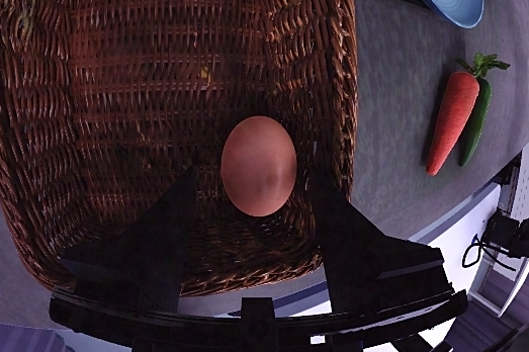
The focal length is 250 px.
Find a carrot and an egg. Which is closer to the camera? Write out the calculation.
Carrot: pixel (460, 82), depth ~ 20.0 cm
Egg: pixel (268, 184), depth ~ 12.7 cm
Depths: 12.7 < 20.0
Closer to the camera: egg
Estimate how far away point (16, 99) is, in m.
0.09
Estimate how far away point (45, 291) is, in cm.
16.0
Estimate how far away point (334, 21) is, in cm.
11.6
